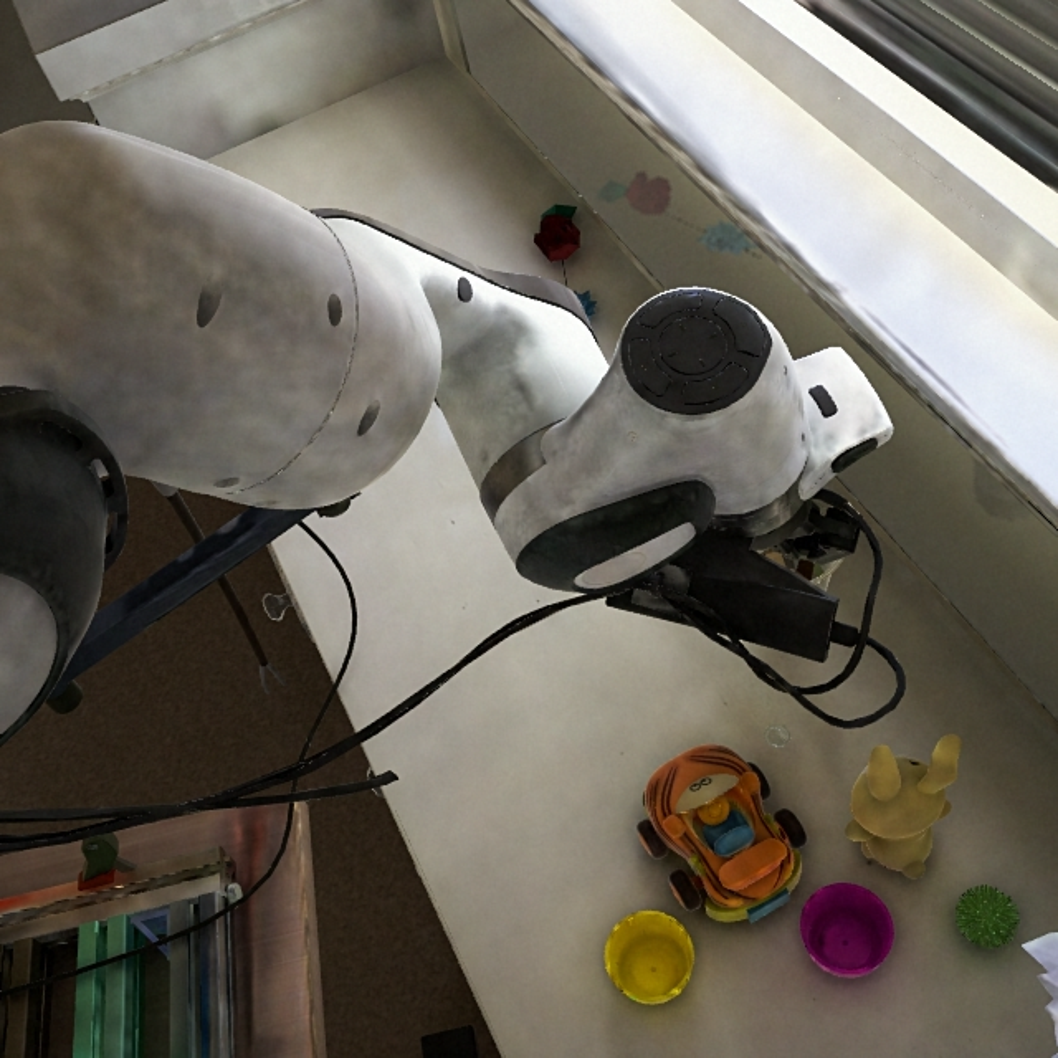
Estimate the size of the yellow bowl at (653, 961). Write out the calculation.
Actual size ≈ 6.1 cm
Opposite edges: (649, 911), (649, 1003)
Size in the image = 1003 − 911 = 92 px
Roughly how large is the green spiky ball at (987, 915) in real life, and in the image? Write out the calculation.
Actual size ≈ 3.7 cm
Opposite edges: (974, 942), (1000, 891)
Size in the image = √((1000 − 974)² + (942 − 891)²) = 57 px
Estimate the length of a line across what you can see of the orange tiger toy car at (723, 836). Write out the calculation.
Actual size ≈ 12.0 cm
Opposite edges: (674, 758), (770, 910)
Size in the image = √((770 − 674)² + (910 − 758)²) = 180 px
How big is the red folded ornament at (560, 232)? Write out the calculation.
Actual size ≈ 4.6 cm
Opposite edges: (542, 253), (571, 221)
Size in the image = √((571 − 542)² + (253 − 221)²) = 43 px
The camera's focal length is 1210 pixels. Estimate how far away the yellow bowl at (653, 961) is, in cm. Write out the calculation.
Depth = focal length × actual size ÷ size in the image = 1210 × 6.1 ÷ 92 = 80.2 cm
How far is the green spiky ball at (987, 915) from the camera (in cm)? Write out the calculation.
Depth = focal length × actual size ÷ size in the image = 1210 × 3.7 ÷ 57 = 78.5 cm
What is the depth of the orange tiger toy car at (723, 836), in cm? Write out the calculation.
Depth = focal length × actual size ÷ size in the image = 1210 × 12.0 ÷ 180 = 80.7 cm
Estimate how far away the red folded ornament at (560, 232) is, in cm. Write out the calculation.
Depth = focal length × actual size ÷ size in the image = 1210 × 4.6 ÷ 43 = 129.4 cm
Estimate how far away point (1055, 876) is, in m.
0.815
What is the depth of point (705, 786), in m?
0.826
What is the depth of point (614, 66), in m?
0.966
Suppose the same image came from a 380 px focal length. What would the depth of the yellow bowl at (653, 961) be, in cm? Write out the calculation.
Depth = focal length × actual size ÷ size in the image = 380 × 6.1 ÷ 92 = 25.2 cm
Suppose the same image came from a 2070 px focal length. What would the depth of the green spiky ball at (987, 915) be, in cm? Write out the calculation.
Depth = focal length × actual size ÷ size in the image = 2070 × 3.7 ÷ 57 = 134.4 cm
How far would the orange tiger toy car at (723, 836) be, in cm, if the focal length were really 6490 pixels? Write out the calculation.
Depth = focal length × actual size ÷ size in the image = 6490 × 12.0 ÷ 180 = 432.7 cm
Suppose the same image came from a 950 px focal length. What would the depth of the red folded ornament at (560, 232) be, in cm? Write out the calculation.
Depth = focal length × actual size ÷ size in the image = 950 × 4.6 ÷ 43 = 101.6 cm
